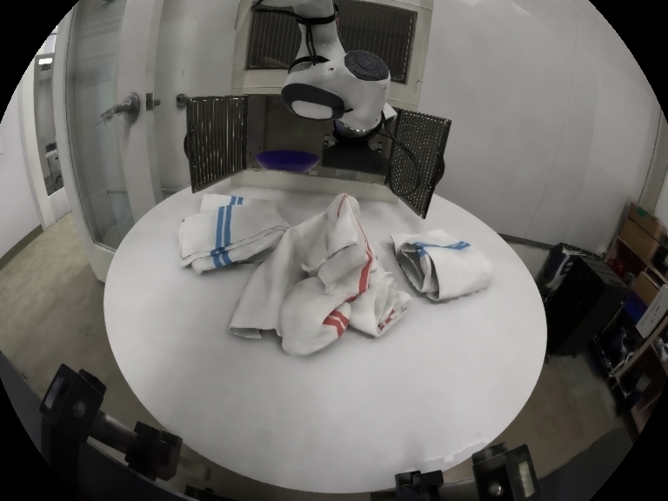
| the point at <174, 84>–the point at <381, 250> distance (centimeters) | 103.7 |
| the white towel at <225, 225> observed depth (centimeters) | 36.8 |
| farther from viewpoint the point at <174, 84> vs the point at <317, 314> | point at <174, 84> |
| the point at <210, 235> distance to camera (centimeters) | 36.5 |
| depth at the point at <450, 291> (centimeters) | 32.0 |
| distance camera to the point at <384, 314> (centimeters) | 26.6 |
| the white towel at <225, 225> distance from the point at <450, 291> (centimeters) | 35.8 |
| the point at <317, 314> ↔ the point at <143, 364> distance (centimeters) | 20.5 |
